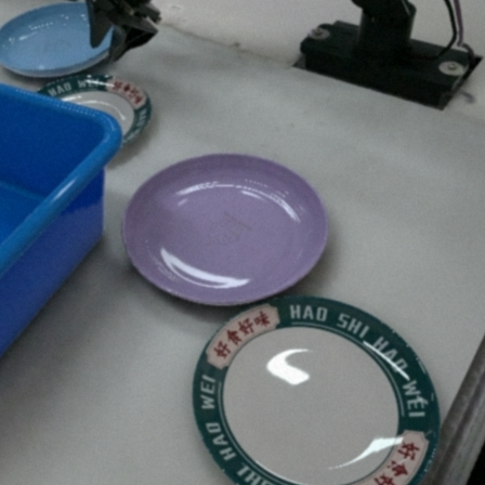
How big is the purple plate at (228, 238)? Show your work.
True size: about 19.9 cm
Edge pixels: (121, 228), (328, 228)
Size in pixels = 328 - 121 = 207 px
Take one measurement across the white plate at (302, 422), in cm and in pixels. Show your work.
True size: about 18.1 cm
Edge pixels: (192, 407), (439, 407)
Size in pixels = 439 - 192 = 247 px
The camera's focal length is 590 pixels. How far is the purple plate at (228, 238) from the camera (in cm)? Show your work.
Distance = focal length * true size / size in pixels = 590 * 19.9 / 207 = 56.7 cm
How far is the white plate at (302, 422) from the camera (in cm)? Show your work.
Distance = focal length * true size / size in pixels = 590 * 18.1 / 247 = 43.2 cm
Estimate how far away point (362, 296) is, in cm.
52.9
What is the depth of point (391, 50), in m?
0.721
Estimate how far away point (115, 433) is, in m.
0.463
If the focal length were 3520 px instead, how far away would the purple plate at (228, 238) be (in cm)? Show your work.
Distance = focal length * true size / size in pixels = 3520 * 19.9 / 207 = 338.4 cm
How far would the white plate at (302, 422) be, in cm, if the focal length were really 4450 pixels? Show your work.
Distance = focal length * true size / size in pixels = 4450 * 18.1 / 247 = 326.1 cm
